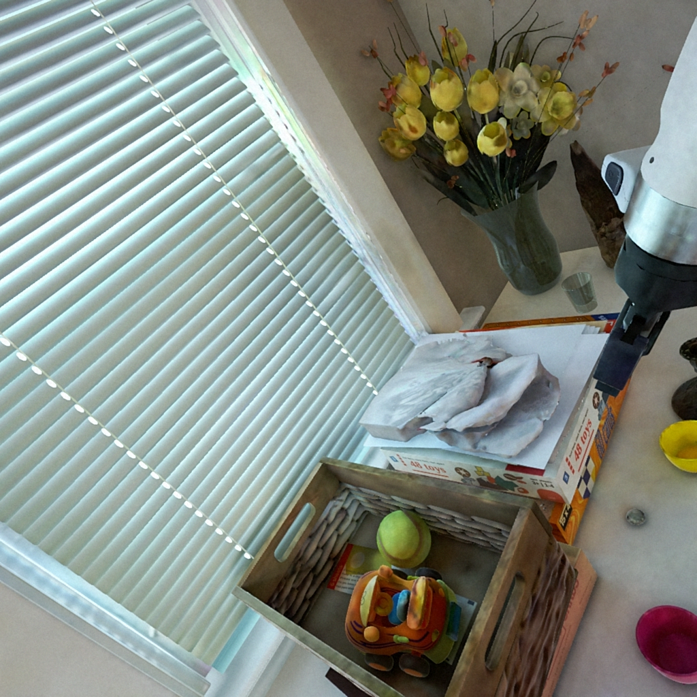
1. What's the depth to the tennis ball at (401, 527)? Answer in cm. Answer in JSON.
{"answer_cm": 55.3}
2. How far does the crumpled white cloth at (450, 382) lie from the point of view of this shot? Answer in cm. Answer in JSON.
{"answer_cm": 65.8}
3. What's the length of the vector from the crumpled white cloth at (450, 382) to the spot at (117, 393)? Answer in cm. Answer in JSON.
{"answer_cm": 41.2}
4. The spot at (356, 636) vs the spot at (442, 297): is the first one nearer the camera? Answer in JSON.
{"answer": true}
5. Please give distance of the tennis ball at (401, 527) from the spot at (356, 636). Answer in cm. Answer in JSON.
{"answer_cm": 11.8}
